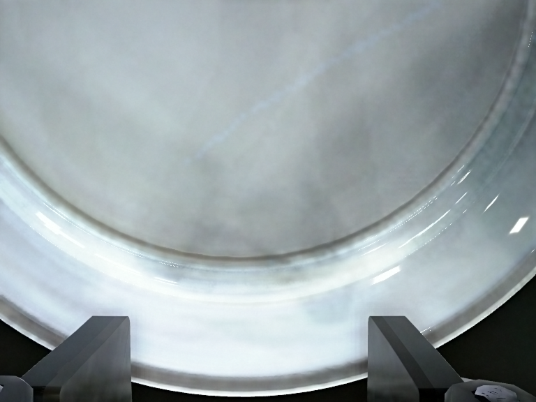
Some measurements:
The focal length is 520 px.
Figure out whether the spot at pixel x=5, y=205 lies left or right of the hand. left
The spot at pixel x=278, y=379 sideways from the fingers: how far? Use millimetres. right: 6
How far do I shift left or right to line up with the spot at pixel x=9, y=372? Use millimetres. left: 59
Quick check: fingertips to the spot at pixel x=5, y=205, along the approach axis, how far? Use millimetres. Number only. 5
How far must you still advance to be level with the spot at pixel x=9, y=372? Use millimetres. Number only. 13
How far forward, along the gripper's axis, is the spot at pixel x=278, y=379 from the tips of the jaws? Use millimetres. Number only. 10
